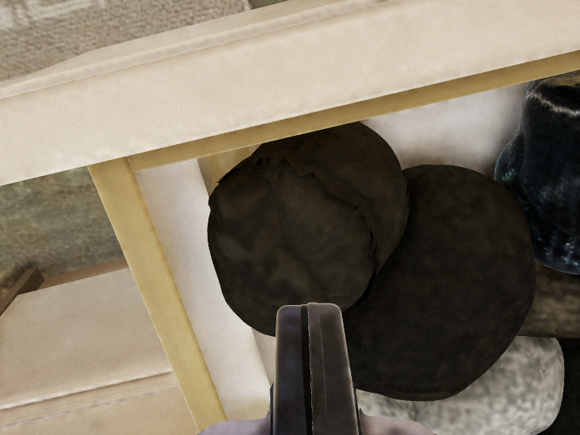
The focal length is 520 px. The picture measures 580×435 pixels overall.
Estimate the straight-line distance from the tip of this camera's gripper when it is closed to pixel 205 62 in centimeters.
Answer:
6.5

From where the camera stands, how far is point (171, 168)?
199mm

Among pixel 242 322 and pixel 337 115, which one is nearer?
pixel 337 115

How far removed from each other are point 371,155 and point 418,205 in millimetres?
33

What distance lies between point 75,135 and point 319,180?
3.08 inches

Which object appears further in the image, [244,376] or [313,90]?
[244,376]

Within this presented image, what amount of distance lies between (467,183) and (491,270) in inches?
1.42

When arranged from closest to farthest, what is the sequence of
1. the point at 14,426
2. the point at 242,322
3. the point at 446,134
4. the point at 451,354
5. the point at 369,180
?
the point at 369,180 < the point at 451,354 < the point at 446,134 < the point at 242,322 < the point at 14,426

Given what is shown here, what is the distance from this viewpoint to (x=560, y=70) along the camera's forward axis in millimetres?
147

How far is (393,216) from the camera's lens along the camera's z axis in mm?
192

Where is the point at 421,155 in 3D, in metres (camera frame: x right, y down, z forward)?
(0.061, -0.029, 0.245)

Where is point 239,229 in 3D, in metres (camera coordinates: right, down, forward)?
(-0.017, 0.004, 0.171)

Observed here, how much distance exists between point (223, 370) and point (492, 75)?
5.77 inches

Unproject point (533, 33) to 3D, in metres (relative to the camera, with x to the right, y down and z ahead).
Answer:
(0.053, -0.040, 0.114)

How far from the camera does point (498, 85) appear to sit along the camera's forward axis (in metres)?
0.149

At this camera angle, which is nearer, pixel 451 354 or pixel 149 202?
pixel 149 202

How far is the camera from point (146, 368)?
1.851ft

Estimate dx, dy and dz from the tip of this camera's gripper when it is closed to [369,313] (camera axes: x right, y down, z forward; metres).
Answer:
(0.029, 0.014, 0.107)

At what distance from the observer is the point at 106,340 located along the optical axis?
2.078 feet

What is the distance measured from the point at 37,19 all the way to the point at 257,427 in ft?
2.600

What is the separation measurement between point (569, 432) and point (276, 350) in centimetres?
24.0

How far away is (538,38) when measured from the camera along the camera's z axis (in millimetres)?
115

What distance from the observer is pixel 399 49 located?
0.115 meters

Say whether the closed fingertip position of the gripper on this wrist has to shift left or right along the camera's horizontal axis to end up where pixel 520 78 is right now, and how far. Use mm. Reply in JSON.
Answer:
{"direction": "right", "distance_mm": 62}

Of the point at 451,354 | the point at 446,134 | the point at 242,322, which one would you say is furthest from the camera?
the point at 242,322

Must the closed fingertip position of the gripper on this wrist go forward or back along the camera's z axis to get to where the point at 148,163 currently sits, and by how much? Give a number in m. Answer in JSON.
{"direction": "forward", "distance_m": 0.051}

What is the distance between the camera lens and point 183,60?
4.56 inches
